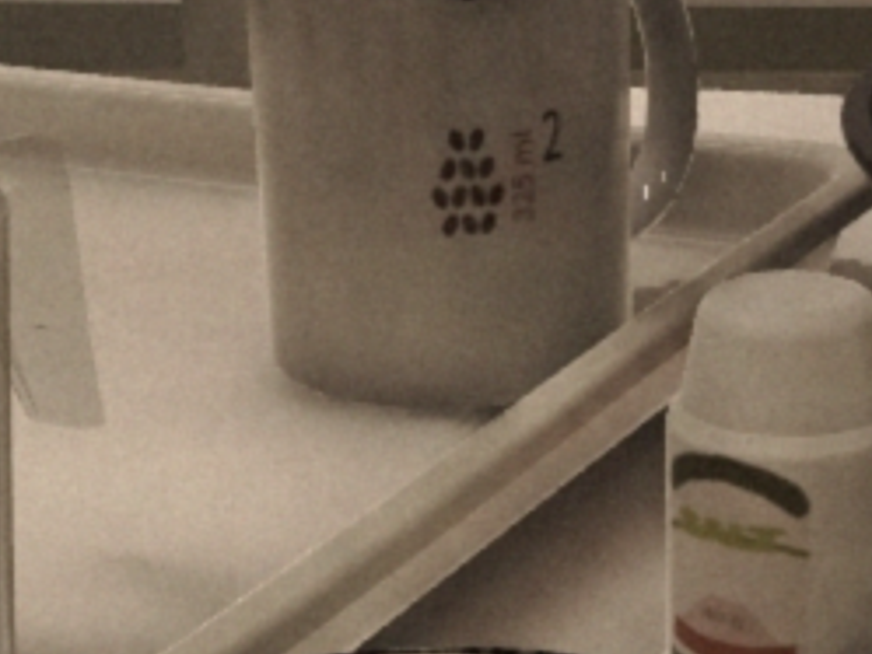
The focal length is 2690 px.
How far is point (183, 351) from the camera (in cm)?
60.9
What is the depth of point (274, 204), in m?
0.57
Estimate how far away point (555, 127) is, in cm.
55.3
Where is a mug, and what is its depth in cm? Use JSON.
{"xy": [457, 215], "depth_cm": 55.1}
